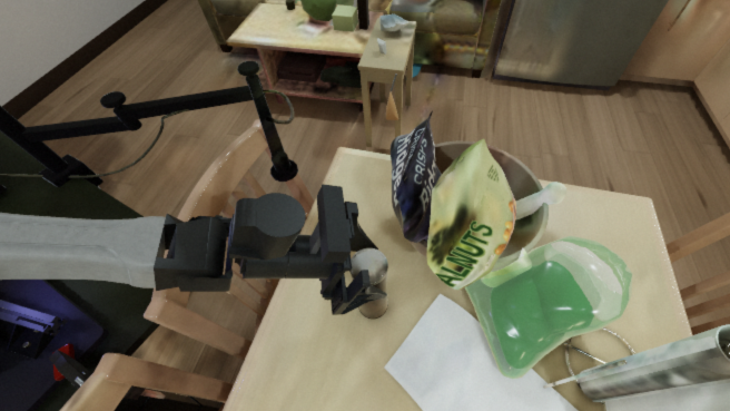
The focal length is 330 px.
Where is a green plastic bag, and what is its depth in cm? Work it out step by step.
Pixel: (570, 275)
Edges: (485, 334), (618, 255)
Apparent size = sqrt((618 - 485)^2 + (334 - 255)^2) = 155 px
Physical size ≈ 23.9 cm
Depth = focal length * physical size / apparent size = 330 * 23.9 / 155 = 50.9 cm
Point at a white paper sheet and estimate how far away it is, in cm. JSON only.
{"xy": [441, 362], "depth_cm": 55.2}
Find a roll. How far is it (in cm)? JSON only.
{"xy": [693, 370], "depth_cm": 33.6}
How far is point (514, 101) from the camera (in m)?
2.134
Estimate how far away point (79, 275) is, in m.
0.330
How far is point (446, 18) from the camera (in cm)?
198.6
